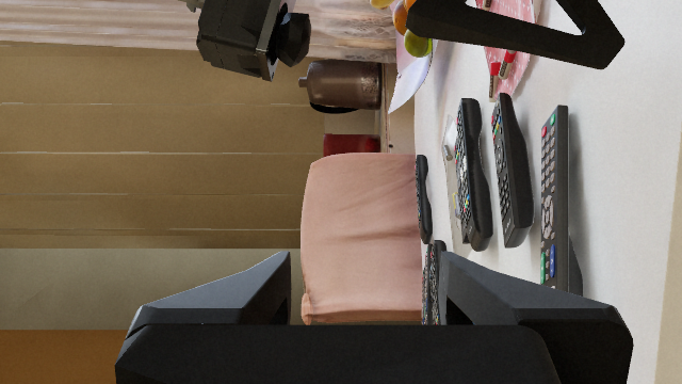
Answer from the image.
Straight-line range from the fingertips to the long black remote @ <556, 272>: 0.376 meters.
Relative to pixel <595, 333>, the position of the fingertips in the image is higher.
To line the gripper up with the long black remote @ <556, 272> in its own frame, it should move 0.146 meters right and 0.176 meters down.
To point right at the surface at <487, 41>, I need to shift 0.050 meters right and 0.034 meters up.
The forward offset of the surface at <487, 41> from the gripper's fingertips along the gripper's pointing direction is 0.118 meters.
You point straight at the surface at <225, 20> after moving 0.043 meters left and 0.054 meters up.
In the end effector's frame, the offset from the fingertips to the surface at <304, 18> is 0.018 meters left, 0.053 meters up and 0.071 meters forward.
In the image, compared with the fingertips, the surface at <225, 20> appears higher.
